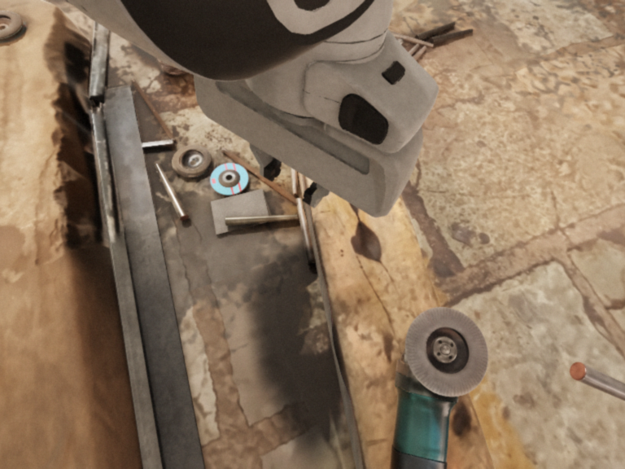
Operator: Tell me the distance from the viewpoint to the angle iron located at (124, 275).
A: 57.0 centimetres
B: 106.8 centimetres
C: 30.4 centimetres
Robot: A
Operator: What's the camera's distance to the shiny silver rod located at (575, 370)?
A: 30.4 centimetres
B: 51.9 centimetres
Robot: A
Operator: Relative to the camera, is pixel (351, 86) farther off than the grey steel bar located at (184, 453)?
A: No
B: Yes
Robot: A
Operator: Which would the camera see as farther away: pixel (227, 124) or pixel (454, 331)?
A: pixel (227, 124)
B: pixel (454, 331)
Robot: B
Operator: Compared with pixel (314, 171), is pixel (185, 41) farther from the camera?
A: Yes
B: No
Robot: B
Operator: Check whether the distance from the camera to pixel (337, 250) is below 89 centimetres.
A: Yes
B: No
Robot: A
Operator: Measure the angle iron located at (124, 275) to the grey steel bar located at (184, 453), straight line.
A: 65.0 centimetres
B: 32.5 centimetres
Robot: B
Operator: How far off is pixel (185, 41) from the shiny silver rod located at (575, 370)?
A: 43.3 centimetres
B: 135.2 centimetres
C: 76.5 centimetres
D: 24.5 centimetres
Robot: A
